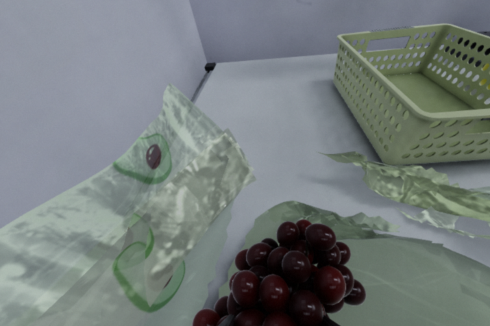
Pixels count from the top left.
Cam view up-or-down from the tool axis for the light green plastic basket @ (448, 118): Up.
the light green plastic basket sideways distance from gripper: Right: 6.4 inches.
